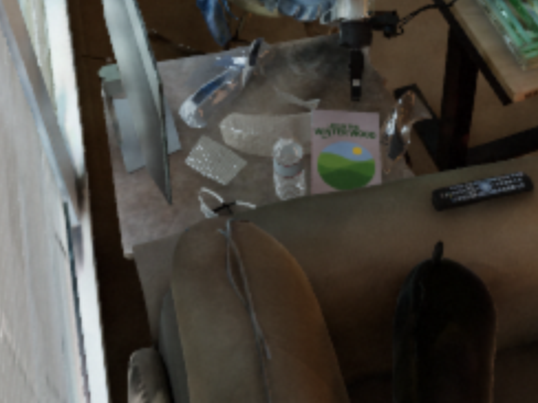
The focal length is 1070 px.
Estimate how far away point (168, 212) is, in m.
2.285
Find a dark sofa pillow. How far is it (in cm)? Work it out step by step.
Position in the image: (437, 357)
Edge pixels: (392, 390), (491, 395)
Size in the image = √((491 − 392)² + (395 − 390)²) = 99 px
True size ≈ 17.7 cm
Distance = focal length × true size ÷ size in the image = 1070 × 17.7 ÷ 99 = 191.3 cm
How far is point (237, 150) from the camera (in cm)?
238.8
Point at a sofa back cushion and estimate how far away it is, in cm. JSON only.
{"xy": [283, 390], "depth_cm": 172.9}
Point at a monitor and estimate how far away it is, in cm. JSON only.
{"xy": [146, 128], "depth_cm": 206.4}
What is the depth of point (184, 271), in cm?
183.9
